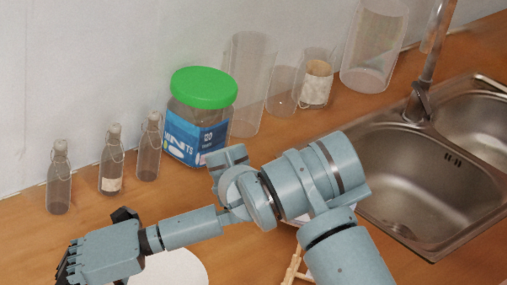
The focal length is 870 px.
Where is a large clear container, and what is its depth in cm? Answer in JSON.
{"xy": [372, 34], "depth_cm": 207.2}
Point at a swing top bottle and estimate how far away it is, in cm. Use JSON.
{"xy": [148, 155], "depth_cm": 170.6}
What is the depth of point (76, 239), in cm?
134.1
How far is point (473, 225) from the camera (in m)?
1.793
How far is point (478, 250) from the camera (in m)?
1.728
